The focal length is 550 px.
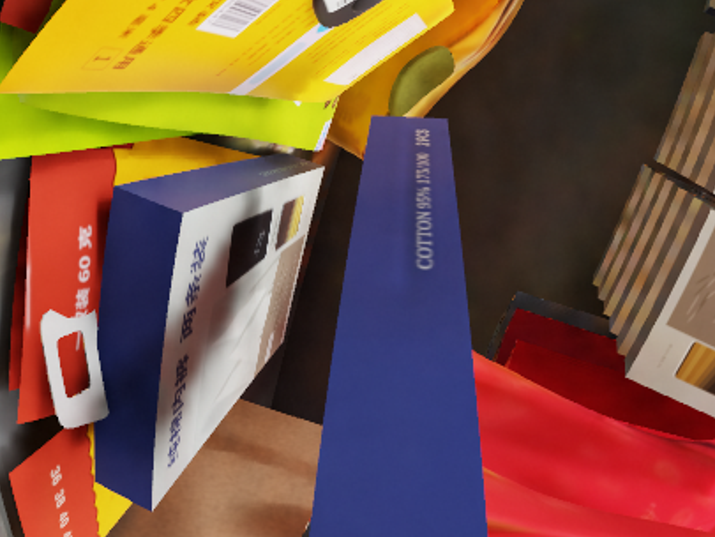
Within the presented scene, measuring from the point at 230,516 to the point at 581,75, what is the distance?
0.48m

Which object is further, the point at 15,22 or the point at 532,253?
the point at 532,253

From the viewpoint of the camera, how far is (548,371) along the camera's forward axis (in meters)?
0.39

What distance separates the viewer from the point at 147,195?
0.598ft

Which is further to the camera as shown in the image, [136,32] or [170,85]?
[170,85]

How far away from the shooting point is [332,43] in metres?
0.23

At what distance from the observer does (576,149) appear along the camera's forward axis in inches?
19.31

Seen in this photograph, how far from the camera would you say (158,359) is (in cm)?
19.2

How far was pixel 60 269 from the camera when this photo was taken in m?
0.17

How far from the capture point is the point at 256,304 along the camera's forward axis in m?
0.30

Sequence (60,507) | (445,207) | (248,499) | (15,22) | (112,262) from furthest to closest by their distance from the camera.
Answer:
(248,499) > (60,507) > (112,262) > (445,207) > (15,22)

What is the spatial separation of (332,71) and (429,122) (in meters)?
0.09

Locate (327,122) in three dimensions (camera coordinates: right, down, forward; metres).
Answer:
(-0.022, -0.100, 0.366)

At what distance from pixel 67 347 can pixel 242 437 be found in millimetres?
221

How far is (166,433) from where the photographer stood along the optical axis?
0.696 ft

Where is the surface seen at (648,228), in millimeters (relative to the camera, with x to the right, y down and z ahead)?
(234, -32, 394)
